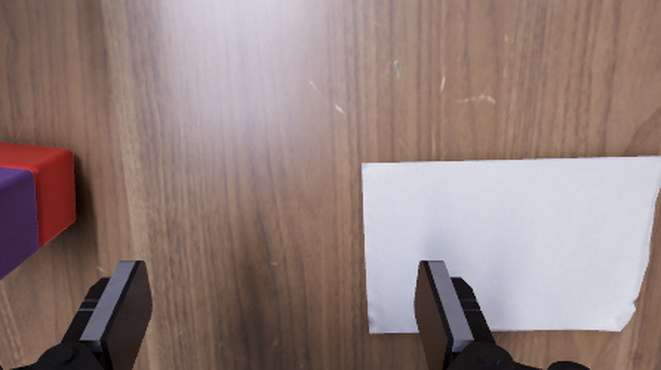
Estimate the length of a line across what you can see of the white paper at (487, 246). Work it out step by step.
True size ~ 15.4 cm
Opposite edges: (364, 250), (649, 243)
Apparent size = sqrt((649 - 364)**2 + (250 - 243)**2) = 285 px
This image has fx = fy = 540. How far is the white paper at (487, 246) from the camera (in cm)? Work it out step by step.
Distance from the camera = focal length * true size / apparent size = 540 * 15.4 / 285 = 29.2 cm
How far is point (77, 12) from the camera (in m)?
0.267
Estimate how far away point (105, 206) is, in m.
0.300
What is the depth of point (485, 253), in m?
0.301
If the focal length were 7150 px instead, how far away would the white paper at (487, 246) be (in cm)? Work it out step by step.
Distance from the camera = focal length * true size / apparent size = 7150 * 15.4 / 285 = 386.4 cm
